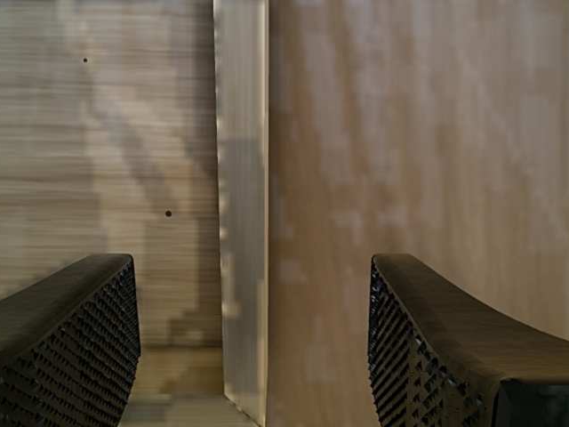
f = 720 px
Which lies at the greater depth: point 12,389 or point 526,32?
Point 526,32

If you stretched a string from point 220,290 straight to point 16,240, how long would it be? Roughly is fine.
2 in

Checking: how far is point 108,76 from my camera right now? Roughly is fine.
6 in

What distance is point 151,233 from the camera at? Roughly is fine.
6 in

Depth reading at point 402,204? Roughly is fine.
6 in

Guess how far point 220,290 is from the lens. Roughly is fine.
6 in

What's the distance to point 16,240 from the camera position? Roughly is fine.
6 in

